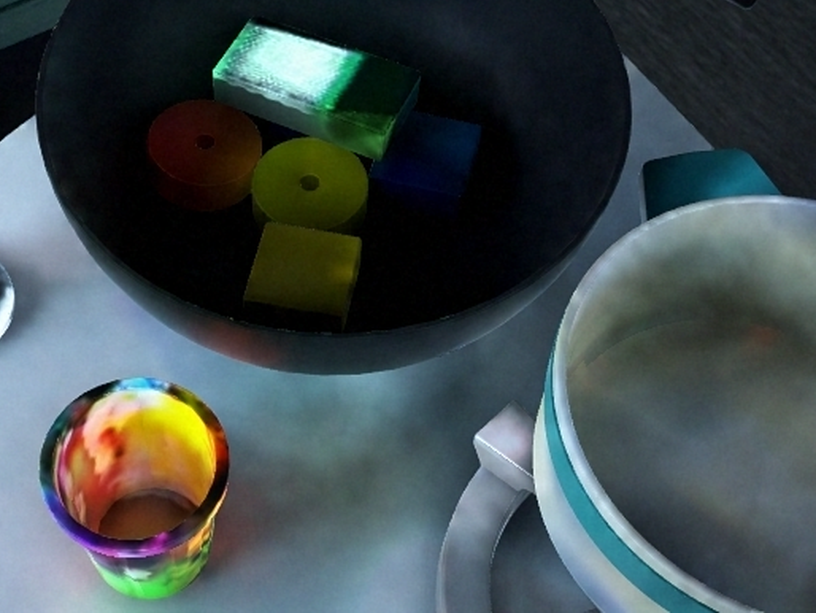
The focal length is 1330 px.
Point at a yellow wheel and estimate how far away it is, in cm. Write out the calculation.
Pixel: (329, 202)
Edge pixels: (251, 183), (368, 187)
Size in the image = √((368 - 251)² + (187 - 183)²) = 117 px
Physical size ≈ 3.7 cm
Depth = focal length × physical size / size in the image = 1330 × 3.7 / 117 = 42.1 cm
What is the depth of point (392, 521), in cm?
40.8
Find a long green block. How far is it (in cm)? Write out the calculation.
Pixel: (364, 113)
Edge pixels: (224, 54), (406, 118)
Size in the image = √((406 - 224)² + (118 - 54)²) = 193 px
Physical size ≈ 6.2 cm
Depth = focal length × physical size / size in the image = 1330 × 6.2 / 193 = 42.7 cm
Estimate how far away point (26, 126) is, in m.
0.50
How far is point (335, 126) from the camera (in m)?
0.41
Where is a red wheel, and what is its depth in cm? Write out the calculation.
Pixel: (192, 140)
Edge pixels: (146, 155), (260, 155)
Size in the image = 260 - 146 = 114 px
Physical size ≈ 3.6 cm
Depth = focal length × physical size / size in the image = 1330 × 3.6 / 114 = 42.0 cm
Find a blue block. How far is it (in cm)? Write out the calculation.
Pixel: (429, 145)
Edge pixels: (412, 210), (433, 116)
Size in the image = √((433 - 412)² + (210 - 116)²) = 96 px
Physical size ≈ 3.2 cm
Depth = focal length × physical size / size in the image = 1330 × 3.2 / 96 = 44.3 cm
